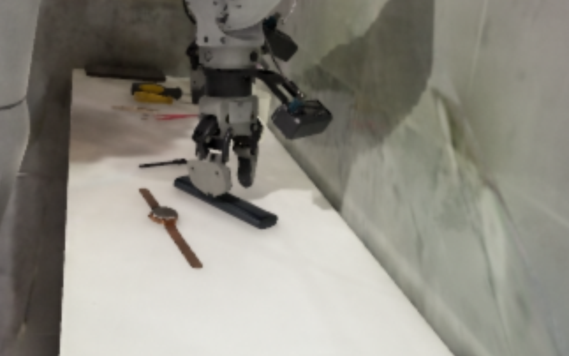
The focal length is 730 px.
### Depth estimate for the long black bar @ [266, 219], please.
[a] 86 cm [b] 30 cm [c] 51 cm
a

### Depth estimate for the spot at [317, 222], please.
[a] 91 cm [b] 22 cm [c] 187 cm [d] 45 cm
a

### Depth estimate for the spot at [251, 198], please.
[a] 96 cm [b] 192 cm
a

